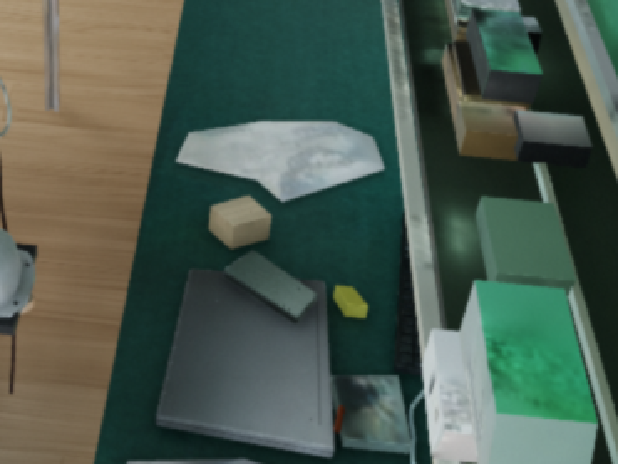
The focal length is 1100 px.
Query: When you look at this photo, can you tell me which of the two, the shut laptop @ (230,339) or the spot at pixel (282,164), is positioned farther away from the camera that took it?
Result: the spot at pixel (282,164)
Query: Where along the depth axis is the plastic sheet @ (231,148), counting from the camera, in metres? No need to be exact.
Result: 1.9 metres
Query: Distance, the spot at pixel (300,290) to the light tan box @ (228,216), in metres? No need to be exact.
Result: 0.2 metres
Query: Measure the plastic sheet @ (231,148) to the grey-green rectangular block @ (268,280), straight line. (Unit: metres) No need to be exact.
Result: 0.4 metres
